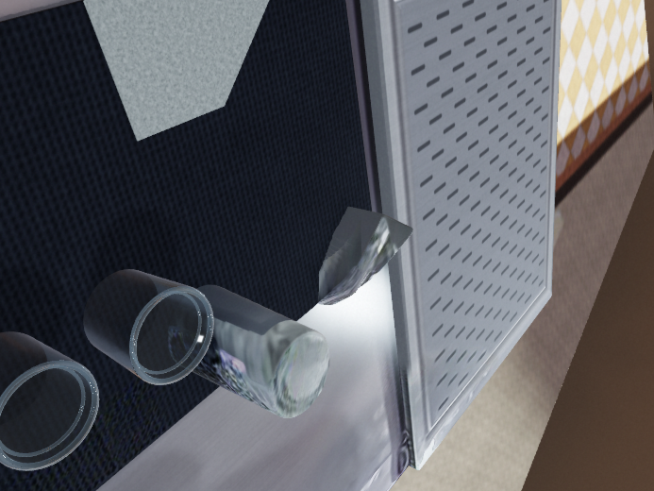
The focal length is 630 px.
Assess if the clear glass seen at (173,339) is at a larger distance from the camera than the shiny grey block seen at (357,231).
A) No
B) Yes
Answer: A
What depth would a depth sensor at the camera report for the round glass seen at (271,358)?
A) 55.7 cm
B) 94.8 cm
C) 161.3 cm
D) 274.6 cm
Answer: A
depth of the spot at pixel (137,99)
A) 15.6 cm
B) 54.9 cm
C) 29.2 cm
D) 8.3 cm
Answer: B
